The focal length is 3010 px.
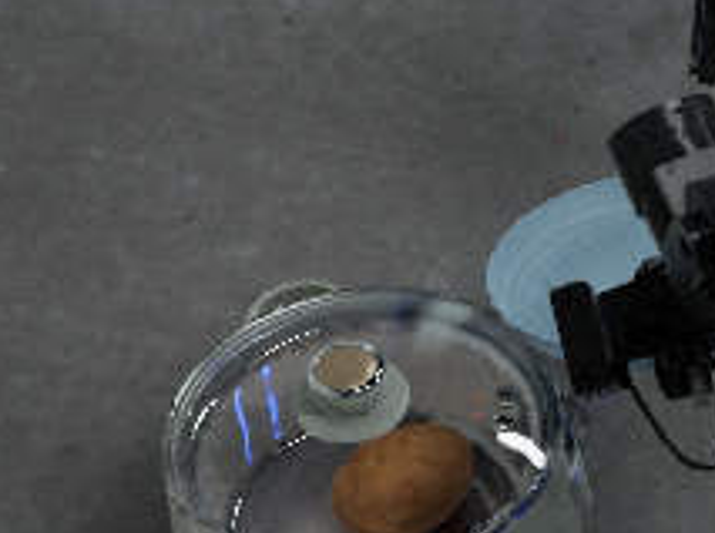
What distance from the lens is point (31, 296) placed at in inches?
82.90

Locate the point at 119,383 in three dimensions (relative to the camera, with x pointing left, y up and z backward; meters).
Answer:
(0.160, -0.079, -2.034)

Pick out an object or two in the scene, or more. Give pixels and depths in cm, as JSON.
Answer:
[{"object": "clear lid", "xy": [330, 470], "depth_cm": 173.8}]

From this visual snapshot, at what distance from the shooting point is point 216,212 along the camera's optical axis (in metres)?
2.145

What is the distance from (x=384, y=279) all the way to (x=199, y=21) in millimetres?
331

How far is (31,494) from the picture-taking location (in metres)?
1.971

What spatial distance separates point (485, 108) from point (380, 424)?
49.3 centimetres

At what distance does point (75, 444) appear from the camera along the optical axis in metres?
1.999

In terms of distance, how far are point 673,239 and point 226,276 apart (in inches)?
25.15

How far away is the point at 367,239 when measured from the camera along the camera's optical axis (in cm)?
210.7

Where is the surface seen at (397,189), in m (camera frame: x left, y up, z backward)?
(-0.029, 0.055, -2.141)

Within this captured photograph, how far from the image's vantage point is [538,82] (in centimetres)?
220.6

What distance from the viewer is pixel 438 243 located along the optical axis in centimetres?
209.6

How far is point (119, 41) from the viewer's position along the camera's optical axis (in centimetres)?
229.7
